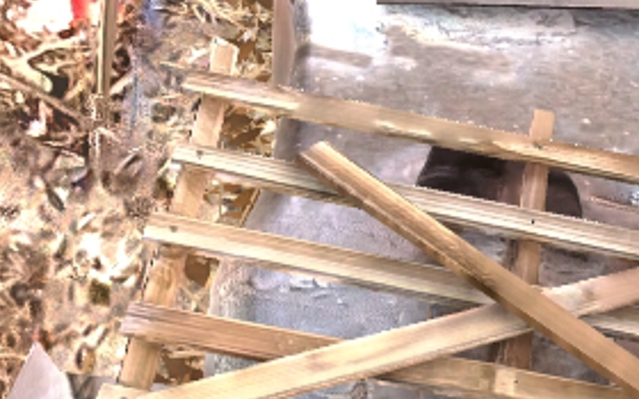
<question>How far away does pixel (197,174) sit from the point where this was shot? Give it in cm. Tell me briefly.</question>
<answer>Roughly 95.7 cm from the viewpoint.</answer>
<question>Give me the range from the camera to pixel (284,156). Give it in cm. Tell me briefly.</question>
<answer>Around 113.6 cm.</answer>
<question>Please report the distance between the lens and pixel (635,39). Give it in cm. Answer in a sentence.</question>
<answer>The camera is 123.2 cm from pixel (635,39).</answer>
